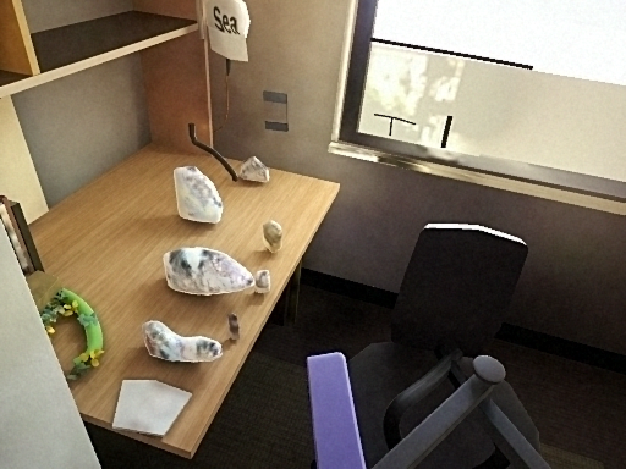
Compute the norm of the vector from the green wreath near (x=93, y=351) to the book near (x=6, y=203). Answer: About 36.6 centimeters.
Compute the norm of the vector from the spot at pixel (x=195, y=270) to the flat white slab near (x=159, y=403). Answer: About 30.1 centimeters.
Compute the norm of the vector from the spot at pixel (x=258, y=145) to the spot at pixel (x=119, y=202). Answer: About 70.6 centimeters.
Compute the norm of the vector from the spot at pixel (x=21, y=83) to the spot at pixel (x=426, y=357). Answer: About 126.9 centimeters.
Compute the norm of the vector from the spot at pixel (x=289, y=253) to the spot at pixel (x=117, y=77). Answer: About 88.3 centimeters.
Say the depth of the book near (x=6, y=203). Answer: About 93.7 centimeters.
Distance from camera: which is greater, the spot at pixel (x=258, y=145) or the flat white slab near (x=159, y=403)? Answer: The spot at pixel (x=258, y=145).
